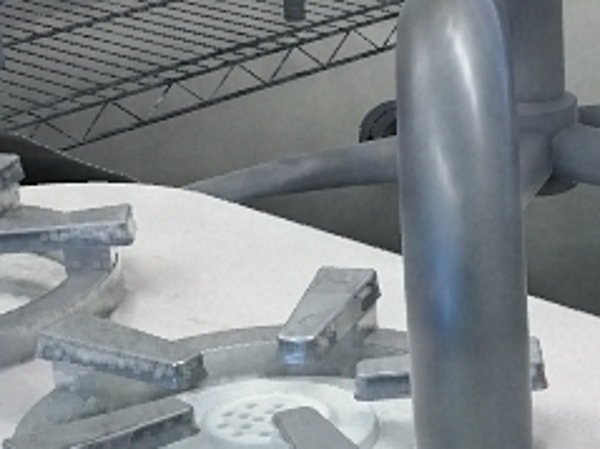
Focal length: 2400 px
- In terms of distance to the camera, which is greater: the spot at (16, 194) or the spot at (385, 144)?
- the spot at (385, 144)
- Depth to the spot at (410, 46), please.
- 15.2 in
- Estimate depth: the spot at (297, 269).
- 29.4 in
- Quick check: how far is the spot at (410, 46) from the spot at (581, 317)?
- 12.5 in
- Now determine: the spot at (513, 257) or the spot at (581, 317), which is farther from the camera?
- the spot at (581, 317)
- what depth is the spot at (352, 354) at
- 25.9 in
